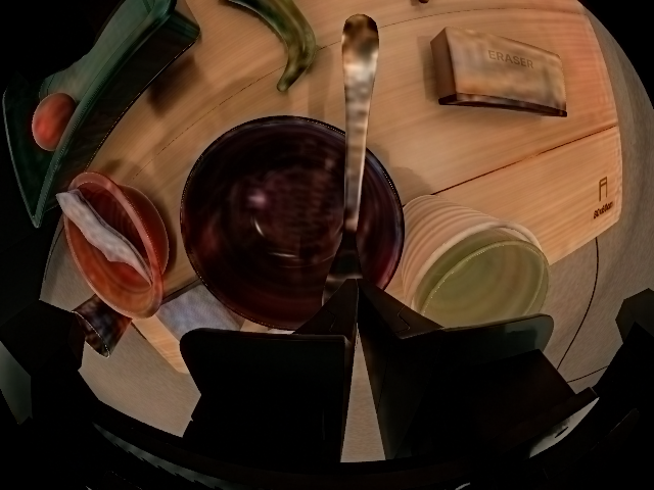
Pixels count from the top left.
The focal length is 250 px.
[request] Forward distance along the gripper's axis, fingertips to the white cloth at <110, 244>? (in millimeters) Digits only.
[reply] 84
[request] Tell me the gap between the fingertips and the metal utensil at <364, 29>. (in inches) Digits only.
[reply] 5.1
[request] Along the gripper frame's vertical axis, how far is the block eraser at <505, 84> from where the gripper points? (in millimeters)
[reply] 127 up
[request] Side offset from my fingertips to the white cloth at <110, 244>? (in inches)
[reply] 10.0 to the left
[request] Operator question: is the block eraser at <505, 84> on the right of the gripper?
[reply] yes
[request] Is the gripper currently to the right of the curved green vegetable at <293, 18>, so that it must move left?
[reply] yes
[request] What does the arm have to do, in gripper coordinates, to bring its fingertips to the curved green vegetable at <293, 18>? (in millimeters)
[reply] 38 to the left, 168 up, 72 forward
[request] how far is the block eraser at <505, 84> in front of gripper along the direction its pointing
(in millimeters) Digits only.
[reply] 58
